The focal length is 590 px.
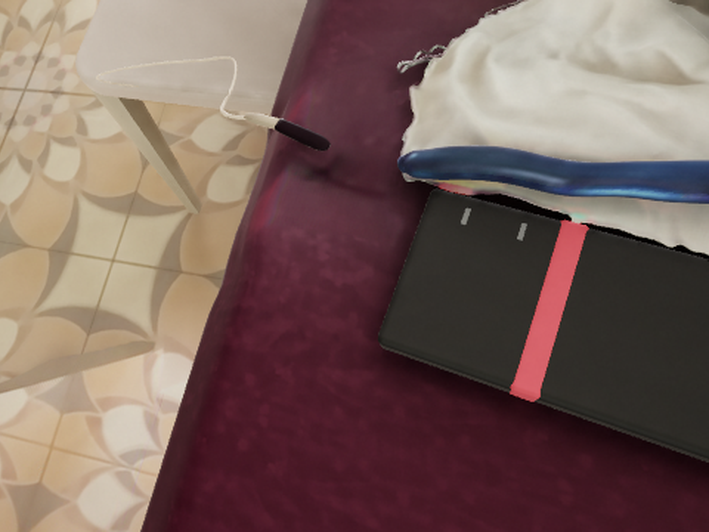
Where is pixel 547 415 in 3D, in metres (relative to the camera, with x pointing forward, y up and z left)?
(0.219, -0.055, -0.070)

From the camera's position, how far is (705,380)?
0.20m

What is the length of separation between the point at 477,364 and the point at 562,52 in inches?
5.43

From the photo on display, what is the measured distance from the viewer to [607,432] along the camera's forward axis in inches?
8.45

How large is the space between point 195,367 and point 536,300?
0.15m

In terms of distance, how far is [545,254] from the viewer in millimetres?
225

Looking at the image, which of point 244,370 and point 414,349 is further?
point 244,370

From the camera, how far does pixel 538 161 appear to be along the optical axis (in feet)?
0.73

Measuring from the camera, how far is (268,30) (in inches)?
30.51

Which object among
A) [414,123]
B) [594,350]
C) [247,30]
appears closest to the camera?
[594,350]

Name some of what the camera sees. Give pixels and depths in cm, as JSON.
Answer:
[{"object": "charging cable", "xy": [279, 126], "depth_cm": 27.3}, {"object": "blue handled nippers", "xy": [510, 169], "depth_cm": 22.5}, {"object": "black rectangular box", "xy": [655, 325], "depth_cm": 21.0}]

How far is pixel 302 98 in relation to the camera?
0.930ft

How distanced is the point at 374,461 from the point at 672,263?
13.0 cm

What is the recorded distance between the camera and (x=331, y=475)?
0.737 feet

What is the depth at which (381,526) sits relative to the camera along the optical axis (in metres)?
0.22

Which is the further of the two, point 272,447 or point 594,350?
point 272,447

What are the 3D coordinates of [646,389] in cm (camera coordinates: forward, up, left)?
(20.4, -4.2, -9.9)

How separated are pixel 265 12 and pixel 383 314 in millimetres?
663
